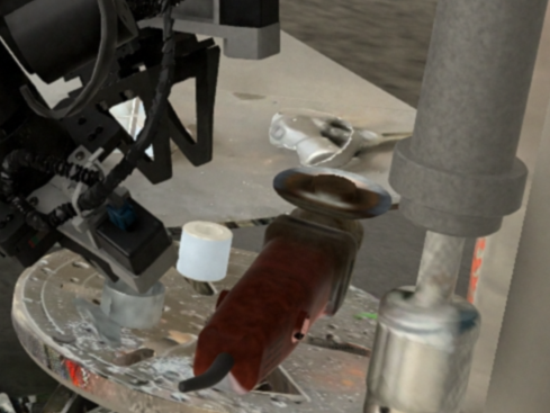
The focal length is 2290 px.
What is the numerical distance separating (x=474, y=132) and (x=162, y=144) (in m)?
0.536

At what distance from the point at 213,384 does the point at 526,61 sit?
41.0cm

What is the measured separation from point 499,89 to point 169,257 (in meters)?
0.343

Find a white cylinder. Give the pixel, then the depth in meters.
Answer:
(212, 240), 1.557 meters

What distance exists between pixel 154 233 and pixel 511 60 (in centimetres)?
32.7

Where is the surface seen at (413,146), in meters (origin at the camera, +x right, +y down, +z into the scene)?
(0.063, -0.027, 1.041)

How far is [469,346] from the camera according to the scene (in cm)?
106.4

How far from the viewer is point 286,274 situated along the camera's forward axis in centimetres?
146.1

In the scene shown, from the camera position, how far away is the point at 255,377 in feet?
4.569

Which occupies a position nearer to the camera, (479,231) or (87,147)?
(479,231)

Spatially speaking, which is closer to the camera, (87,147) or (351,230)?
(87,147)

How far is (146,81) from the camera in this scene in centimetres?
150.8

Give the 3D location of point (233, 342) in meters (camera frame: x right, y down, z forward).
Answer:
(-0.025, 0.082, 1.385)

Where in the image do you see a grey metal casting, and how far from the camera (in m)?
(306,128), 2.397 m

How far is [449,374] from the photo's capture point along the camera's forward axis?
1061 mm

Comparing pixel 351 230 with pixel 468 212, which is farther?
pixel 351 230

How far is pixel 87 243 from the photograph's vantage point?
1306 mm

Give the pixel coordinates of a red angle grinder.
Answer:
[235,358]

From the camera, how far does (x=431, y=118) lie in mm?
1027

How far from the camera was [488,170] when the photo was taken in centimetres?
102.8
